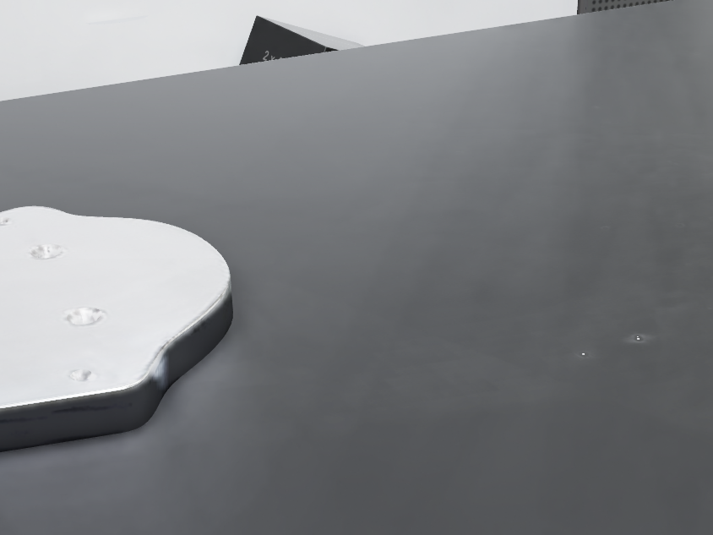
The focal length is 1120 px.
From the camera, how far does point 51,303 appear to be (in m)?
0.47

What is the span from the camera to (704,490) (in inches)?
14.92

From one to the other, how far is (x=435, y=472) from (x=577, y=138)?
14.08 inches

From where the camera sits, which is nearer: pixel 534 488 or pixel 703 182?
pixel 534 488

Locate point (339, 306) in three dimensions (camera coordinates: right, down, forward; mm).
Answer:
(-8, 17, 501)

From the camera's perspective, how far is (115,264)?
1.631 feet

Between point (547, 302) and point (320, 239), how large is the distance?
12.5cm

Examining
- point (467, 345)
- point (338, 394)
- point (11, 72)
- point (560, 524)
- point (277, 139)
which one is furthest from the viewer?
point (11, 72)

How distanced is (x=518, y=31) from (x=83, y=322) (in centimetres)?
57.6

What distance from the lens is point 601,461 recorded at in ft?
1.29

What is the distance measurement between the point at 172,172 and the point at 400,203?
141 mm

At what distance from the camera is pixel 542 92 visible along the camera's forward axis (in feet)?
2.56

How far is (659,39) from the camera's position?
90.2 cm

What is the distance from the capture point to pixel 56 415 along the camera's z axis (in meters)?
0.40

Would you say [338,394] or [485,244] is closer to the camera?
[338,394]

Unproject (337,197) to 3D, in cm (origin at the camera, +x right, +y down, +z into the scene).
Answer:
(-1.0, -3.9, 61.5)

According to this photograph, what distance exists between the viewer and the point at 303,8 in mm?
1316
